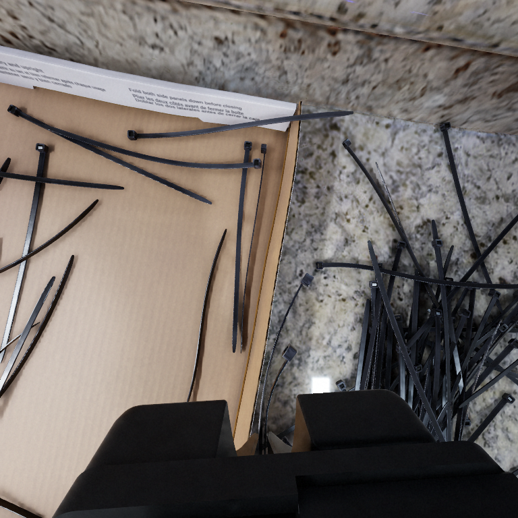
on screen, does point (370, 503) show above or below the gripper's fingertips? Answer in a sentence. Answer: Point (370, 503) appears below the gripper's fingertips in the image.
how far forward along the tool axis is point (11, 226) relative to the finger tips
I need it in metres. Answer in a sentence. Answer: The remaining forward travel before the fingers are even with point (11, 226) is 0.119 m.
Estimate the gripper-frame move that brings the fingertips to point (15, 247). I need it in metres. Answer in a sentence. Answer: Using the gripper's own axes, the move from the fingertips to point (15, 247) is 0.218 m left, 0.090 m up and 0.114 m forward.
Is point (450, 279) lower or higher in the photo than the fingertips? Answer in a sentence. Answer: In the photo, point (450, 279) appears higher than the fingertips.
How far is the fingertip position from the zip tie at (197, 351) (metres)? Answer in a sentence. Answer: From the fingertips, the distance to the zip tie at (197, 351) comes to 0.104 m.
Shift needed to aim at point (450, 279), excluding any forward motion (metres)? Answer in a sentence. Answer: The alignment correction needed for point (450, 279) in the gripper's own frame is 0.190 m right and 0.055 m up.
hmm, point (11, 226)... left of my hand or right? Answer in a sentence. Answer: In the photo, point (11, 226) is found to the left of the gripper.
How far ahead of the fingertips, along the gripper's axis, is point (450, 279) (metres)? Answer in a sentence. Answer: Counting only the direction the gripper points, point (450, 279) is ahead of the jaw tips by 0.110 m.
